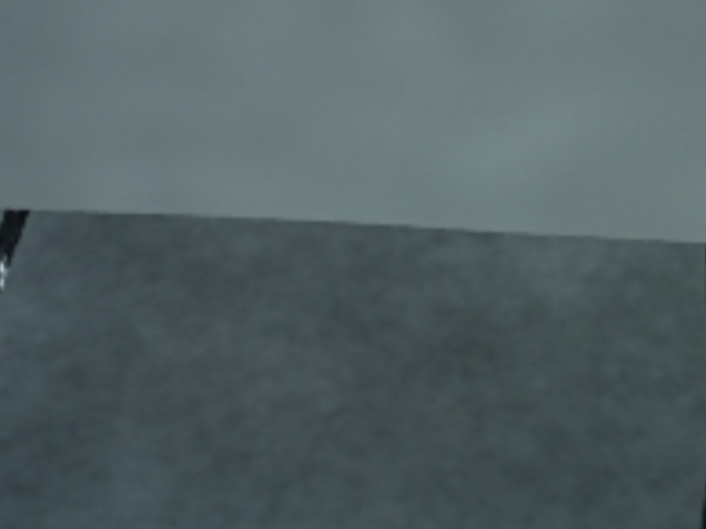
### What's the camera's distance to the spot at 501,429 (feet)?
9.1

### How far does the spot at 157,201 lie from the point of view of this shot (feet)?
7.2

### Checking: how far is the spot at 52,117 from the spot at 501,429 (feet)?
3.3

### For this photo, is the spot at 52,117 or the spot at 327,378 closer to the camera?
spot at 52,117

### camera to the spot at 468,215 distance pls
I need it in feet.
7.1

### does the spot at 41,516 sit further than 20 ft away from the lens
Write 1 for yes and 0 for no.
0

